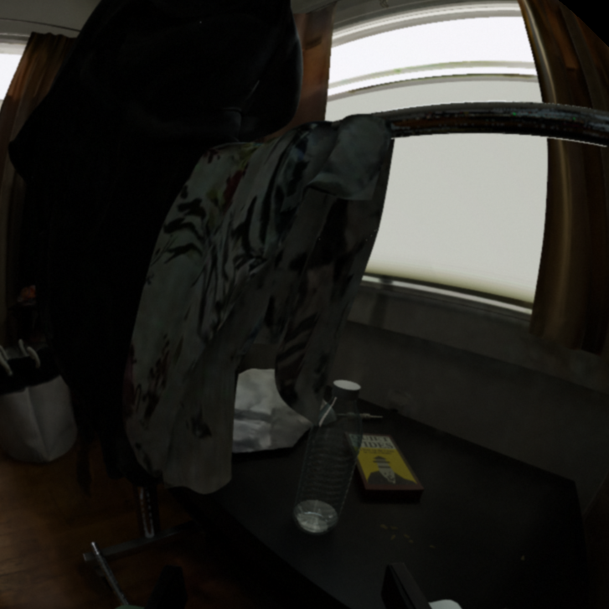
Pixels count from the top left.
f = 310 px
What depth would a depth sensor at the camera report for the clear plastic bottle at (334, 435)? [metres]
Answer: I'd say 0.308 metres.
What is the fingertip distance to the clothes rack at (421, 125)? [metres]
Answer: Something like 0.248 metres.
Would the gripper still be short of the yellow book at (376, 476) after advancing 0.2 metres in the direction it points?
Answer: Yes
Calculate the end-effector-frame translation, excluding approach, that aligns the gripper with the clear plastic bottle at (334, 435). [metres]
Answer: Move the gripper 0.057 metres right and 0.008 metres up.
Checking alignment with the yellow book: does the arm go left or right?
Answer: Confirmed: right.
